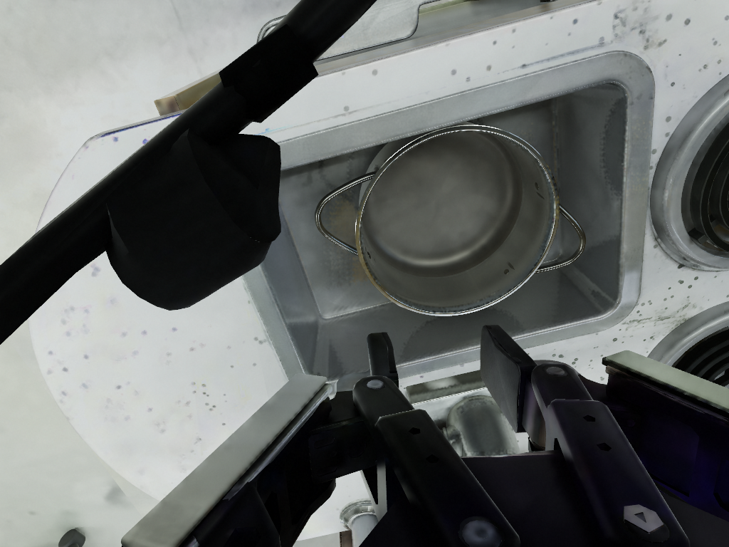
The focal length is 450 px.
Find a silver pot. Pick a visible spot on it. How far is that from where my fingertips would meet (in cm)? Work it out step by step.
Where the fingertips would meet: pixel (433, 350), depth ≈ 17.1 cm
Silver pot: pixel (462, 204), depth ≈ 34.2 cm
Forward = object depth - fingertip depth = 34.2 - 17.1 = 17.1 cm
Right of the fingertips ≈ 4.8 cm
Down from the fingertips ≈ -8.1 cm
Distance = √(forward² + right² + down²) = √(17.1² + 4.8² + (-8.1)²) = 19.5 cm
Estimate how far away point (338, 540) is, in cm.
140.3
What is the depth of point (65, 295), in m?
0.283
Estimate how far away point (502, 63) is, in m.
0.235
